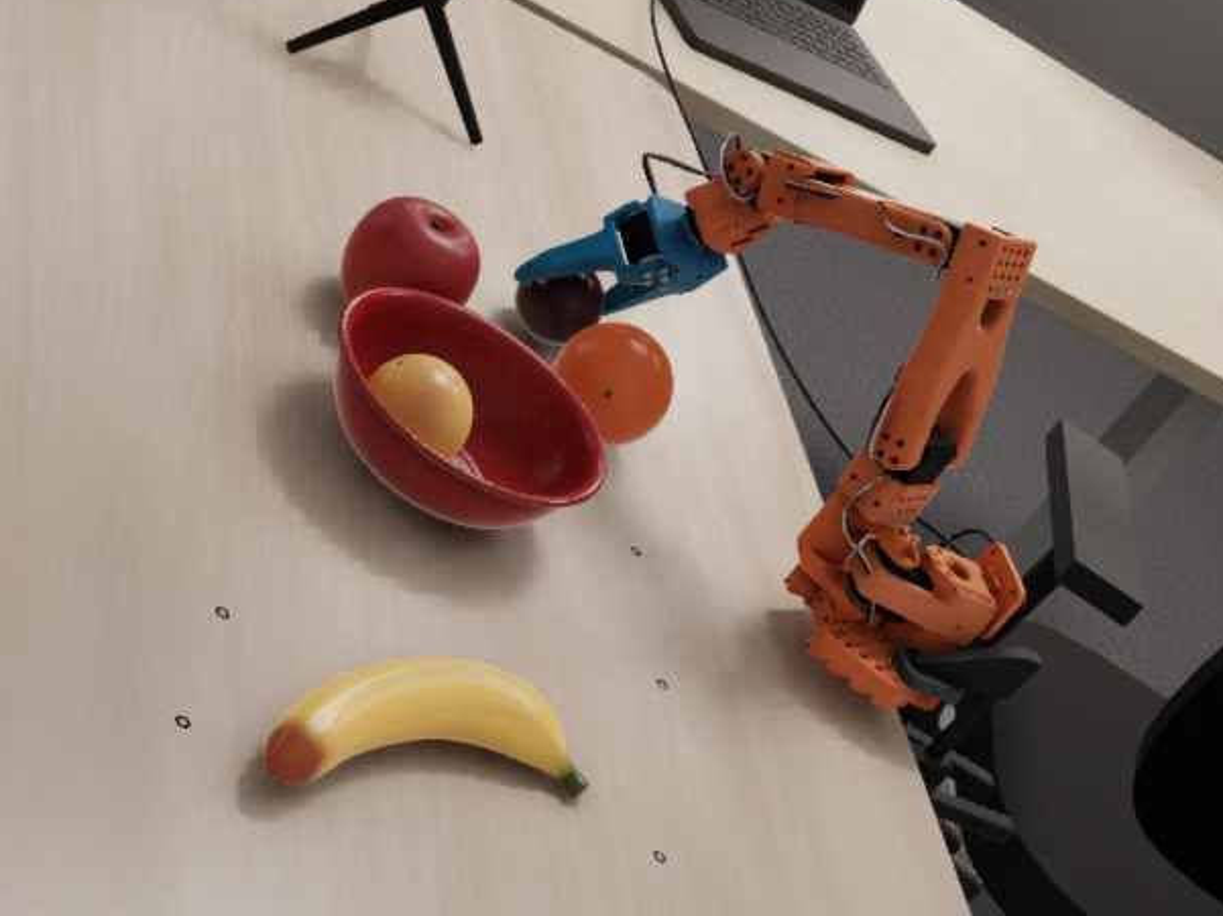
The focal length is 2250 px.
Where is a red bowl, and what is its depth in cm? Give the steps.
Pixel: (530, 479)
Opposite edges: (338, 336), (583, 500)
Span in the image = √((583 − 338)² + (500 − 336)²) = 295 px
Actual span ≈ 15.1 cm
Depth = focal length × actual span / span in the image = 2250 × 15.1 / 295 = 115.2 cm
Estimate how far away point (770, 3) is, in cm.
222.4
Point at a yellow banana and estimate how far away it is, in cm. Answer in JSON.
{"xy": [344, 723], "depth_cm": 95.0}
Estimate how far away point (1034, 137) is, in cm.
252.4
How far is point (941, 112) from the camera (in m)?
2.363
